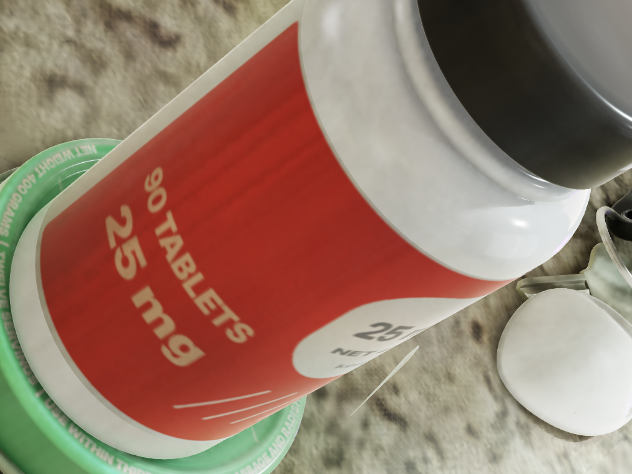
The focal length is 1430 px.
- How much deeper does the white spoon at column 573, row 385 sit in the image than the point at column 233, row 219? Roughly is fine.
- 0.15 metres
- How much deeper does the point at column 554, row 337 sit in the image than the point at column 233, row 451? Roughly is fine.
- 0.09 metres
- How much deeper does the point at column 589, row 286 sit in the image than the point at column 110, row 256? Roughly is fine.
- 0.16 metres
- How much deeper does the point at column 238, row 5 sit in the image than the point at column 294, row 92? Roughly is fine.
- 0.15 metres
- I need the actual distance from the white spoon at column 573, row 385 to the point at column 110, row 256, not the on-screen one. Roughly is fine.
- 0.16 metres
- Give an estimate of the distance between the point at column 238, row 5 and the point at column 233, row 219. Roughly is fine.
- 0.15 metres
